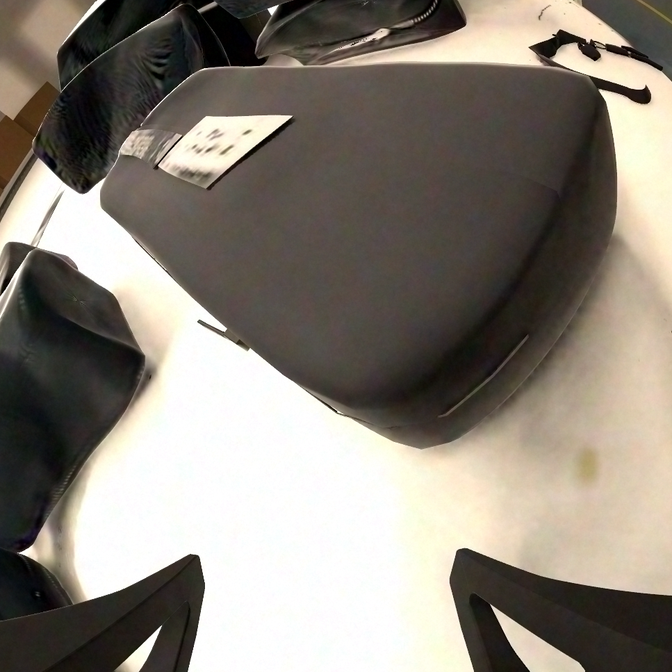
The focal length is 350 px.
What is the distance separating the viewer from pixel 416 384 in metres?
0.073

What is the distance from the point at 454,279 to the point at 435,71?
0.105 metres

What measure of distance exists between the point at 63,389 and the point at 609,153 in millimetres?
321

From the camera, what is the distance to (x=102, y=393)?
0.209 metres

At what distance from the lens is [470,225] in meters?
0.074

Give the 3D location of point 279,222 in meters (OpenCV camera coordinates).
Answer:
(-0.017, -0.035, 0.103)

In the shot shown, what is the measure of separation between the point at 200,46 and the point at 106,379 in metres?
0.336

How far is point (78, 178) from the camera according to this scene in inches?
14.47

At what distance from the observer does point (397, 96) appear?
0.114 m

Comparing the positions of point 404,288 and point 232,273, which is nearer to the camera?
point 404,288

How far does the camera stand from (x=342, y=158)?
4.26 inches

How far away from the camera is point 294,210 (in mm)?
104

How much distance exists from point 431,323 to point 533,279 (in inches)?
1.26

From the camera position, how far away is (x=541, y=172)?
74mm

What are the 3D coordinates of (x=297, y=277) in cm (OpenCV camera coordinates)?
(-1.0, -1.5, 8.9)

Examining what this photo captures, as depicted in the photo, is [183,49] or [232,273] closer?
[232,273]

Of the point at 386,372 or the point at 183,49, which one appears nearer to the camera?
the point at 386,372

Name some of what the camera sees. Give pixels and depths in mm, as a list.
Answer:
- black strap (547, 47): 201 mm
- black pouch (24, 365): 161 mm
